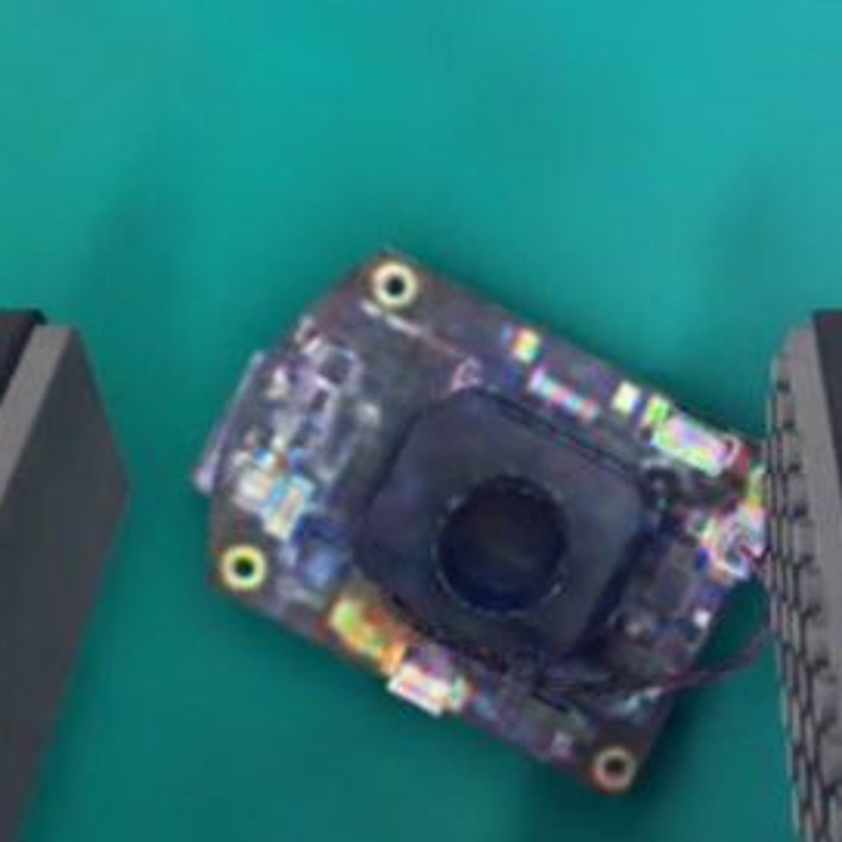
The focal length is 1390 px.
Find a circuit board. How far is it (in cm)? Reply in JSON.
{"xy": [366, 450], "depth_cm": 14.1}
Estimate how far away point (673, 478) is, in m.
0.141
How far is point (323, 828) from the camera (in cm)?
14.7
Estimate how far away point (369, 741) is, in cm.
14.7
